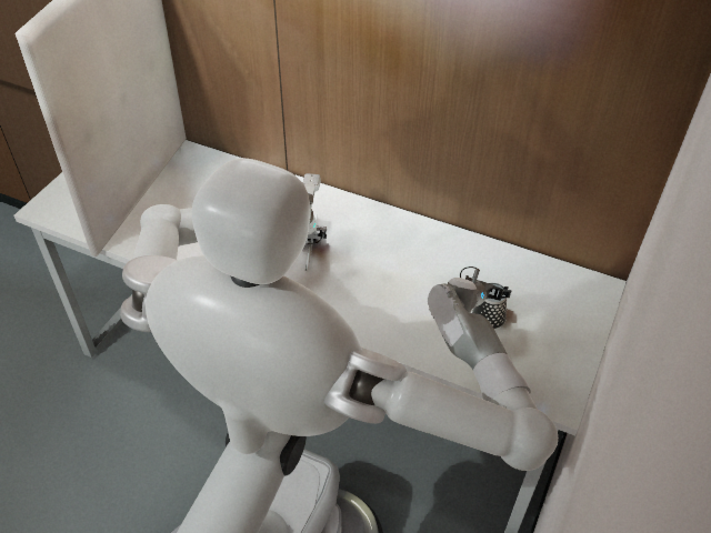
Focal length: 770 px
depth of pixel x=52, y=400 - 2.52 m
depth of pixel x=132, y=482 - 2.33 m
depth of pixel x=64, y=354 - 2.65 m
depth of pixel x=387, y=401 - 1.31 m
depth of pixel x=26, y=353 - 2.65 m
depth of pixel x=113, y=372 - 2.60 m
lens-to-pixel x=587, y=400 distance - 1.77 m
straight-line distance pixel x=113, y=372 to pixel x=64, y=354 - 0.20 m
